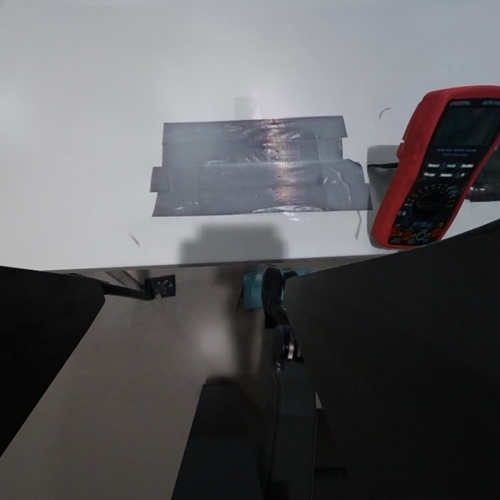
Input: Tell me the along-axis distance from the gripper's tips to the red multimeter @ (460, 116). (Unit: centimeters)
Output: It's 19.0 centimeters.
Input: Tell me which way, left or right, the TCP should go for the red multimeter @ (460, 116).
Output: The red multimeter @ (460, 116)? right.
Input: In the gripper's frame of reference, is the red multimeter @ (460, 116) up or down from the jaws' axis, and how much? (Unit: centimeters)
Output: Move 5.6 centimeters up.
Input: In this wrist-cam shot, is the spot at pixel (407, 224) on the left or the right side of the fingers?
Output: Right!
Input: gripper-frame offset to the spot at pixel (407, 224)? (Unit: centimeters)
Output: Move 24.1 centimeters right, 5.9 centimeters down and 19.1 centimeters forward.
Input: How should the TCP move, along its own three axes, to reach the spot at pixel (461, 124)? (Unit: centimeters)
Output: The hand-frame displacement from the fingertips to the spot at pixel (461, 124) is 24.9 centimeters right, 4.9 centimeters up and 19.0 centimeters forward.
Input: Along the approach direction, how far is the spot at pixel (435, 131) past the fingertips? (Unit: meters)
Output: 0.191 meters along the approach axis.
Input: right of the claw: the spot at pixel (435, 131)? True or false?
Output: true
